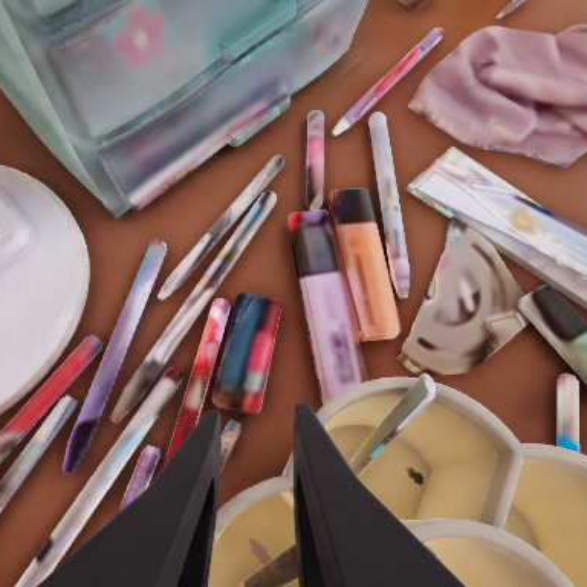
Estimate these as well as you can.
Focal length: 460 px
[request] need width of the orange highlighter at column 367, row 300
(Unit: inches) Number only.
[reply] 1.0
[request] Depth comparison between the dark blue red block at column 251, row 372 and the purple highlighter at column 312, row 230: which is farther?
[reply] purple highlighter
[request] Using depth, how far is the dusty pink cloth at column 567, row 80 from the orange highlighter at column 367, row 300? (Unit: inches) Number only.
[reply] 9.1
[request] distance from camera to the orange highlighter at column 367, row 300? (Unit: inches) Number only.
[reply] 9.8
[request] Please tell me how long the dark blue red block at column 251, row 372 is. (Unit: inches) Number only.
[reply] 2.5
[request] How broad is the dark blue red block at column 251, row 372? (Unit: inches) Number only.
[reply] 0.9
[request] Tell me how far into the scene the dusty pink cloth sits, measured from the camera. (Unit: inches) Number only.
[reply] 12.7
